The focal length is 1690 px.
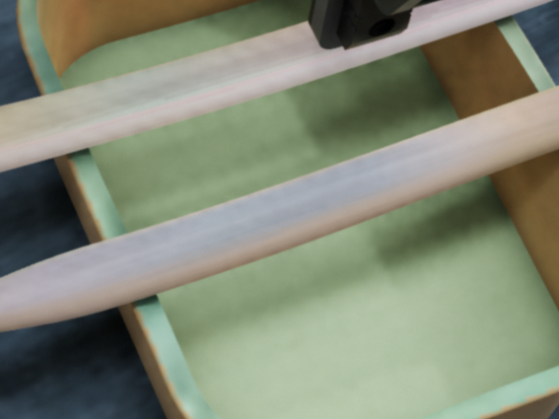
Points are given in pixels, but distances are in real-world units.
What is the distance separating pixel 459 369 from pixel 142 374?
83 millimetres

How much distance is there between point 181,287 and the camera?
1.475 feet

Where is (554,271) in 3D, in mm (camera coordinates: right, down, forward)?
(74, 17, 452)

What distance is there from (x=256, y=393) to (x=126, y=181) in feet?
0.23

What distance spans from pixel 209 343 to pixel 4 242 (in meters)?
0.06

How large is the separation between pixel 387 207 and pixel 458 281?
2.57 inches

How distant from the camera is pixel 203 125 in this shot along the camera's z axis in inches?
18.72

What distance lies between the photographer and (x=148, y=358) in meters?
0.43

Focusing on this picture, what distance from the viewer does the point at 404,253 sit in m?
0.46

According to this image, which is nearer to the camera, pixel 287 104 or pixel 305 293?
pixel 305 293

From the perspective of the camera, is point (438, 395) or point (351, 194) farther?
point (438, 395)

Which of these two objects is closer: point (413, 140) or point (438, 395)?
point (413, 140)

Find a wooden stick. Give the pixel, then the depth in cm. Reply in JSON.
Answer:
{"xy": [307, 199], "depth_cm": 39.2}

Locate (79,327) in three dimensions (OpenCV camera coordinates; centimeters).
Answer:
(-5.3, 3.1, 44.5)

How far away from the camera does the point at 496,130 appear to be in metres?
0.41

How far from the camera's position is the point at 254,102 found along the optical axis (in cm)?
48.1

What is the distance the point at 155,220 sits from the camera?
45.9 centimetres

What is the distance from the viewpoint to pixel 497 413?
1.267 ft
